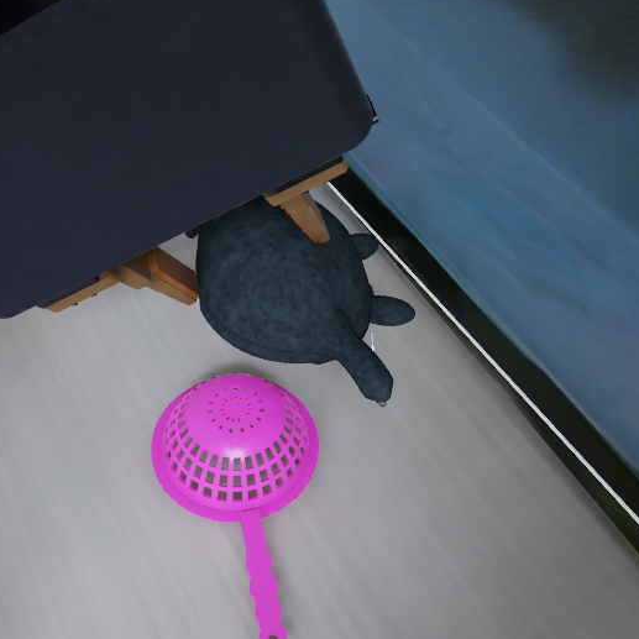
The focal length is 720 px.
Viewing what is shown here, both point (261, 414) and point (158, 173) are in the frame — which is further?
point (261, 414)

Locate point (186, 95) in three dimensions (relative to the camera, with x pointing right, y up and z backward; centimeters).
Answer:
(-3.1, 5.1, -16.7)

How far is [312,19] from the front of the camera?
6.33 inches

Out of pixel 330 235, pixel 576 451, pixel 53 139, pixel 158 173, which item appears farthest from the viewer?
pixel 576 451

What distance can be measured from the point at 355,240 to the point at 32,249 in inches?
6.33

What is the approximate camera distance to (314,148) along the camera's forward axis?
0.202 meters

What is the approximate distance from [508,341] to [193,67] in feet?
0.730

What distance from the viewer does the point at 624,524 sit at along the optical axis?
313mm

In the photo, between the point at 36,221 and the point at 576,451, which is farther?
the point at 576,451

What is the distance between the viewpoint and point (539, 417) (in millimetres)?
335

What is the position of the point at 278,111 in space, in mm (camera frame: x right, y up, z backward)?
(-10, 52, -182)

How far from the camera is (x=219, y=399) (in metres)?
0.311

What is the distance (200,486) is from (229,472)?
0.049 ft

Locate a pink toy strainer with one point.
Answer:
(253, 544)

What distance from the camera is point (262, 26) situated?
0.508 feet

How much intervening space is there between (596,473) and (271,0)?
245 millimetres

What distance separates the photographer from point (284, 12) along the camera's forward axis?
15.4 cm

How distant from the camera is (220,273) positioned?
0.912ft
